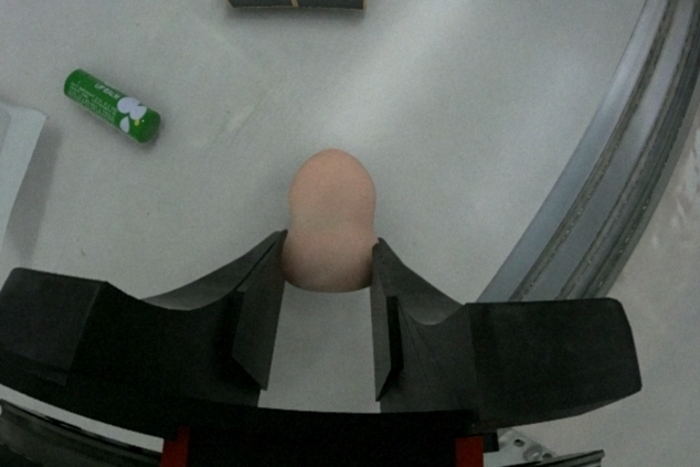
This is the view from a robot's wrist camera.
### What's the overall length of the beige makeup sponge? I need it in cm. Return JSON.
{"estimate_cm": 5.2}

### How much distance separates the camera from the beige makeup sponge? I need it in cm. Return JSON.
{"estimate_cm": 12.6}

### Is the beige makeup sponge's width under 2 centimeters? Return JSON.
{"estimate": false}

